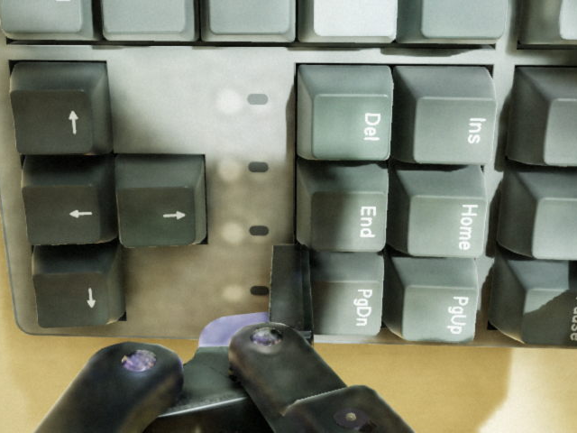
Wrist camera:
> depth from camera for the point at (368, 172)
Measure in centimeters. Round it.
16
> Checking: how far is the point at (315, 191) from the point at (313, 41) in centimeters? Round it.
3
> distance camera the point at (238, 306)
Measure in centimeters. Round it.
17
